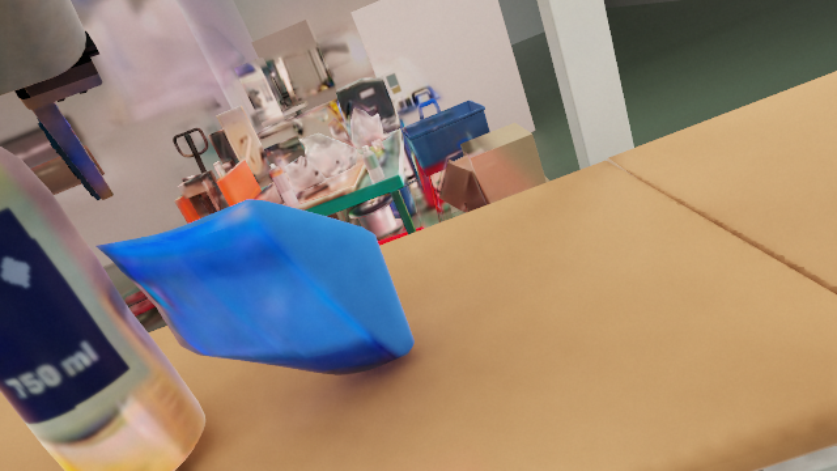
What's the camera's distance to the blue bag seen at 348,295?
Answer: ~258 mm
Tell me if the blue bag seen at 348,295 would slide into a 50 mm opening without touching the sides. (yes/no)
Answer: no
Let me know the length of the blue bag seen at 348,295.
Answer: ~149 mm
